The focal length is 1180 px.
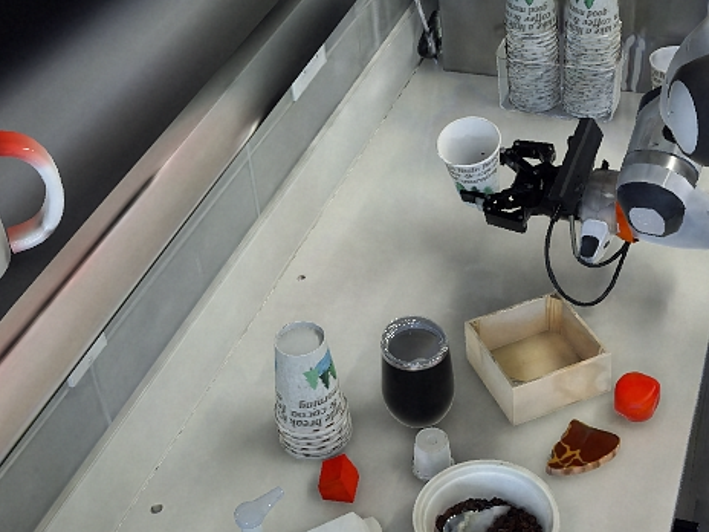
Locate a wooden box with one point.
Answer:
(563,355)

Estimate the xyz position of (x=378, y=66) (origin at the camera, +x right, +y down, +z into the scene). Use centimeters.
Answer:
(3.9, -33.3, 195.1)

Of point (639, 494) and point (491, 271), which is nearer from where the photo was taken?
point (639, 494)

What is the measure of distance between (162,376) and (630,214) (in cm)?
60.8

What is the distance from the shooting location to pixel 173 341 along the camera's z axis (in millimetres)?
1449

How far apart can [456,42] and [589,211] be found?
24.42 inches

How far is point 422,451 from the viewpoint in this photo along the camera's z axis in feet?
4.437

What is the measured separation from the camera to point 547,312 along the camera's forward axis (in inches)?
60.21

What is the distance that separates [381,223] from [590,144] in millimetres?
374

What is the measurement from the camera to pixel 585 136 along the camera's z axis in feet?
4.999

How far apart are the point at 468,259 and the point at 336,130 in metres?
0.308

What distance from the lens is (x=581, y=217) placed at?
1562 mm

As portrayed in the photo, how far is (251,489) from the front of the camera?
1395 mm

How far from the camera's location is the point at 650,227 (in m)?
1.477

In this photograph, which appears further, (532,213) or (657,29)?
(657,29)

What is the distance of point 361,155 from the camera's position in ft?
6.305

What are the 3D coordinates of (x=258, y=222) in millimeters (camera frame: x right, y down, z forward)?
(-131, -60, 1624)

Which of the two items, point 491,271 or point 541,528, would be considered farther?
point 491,271
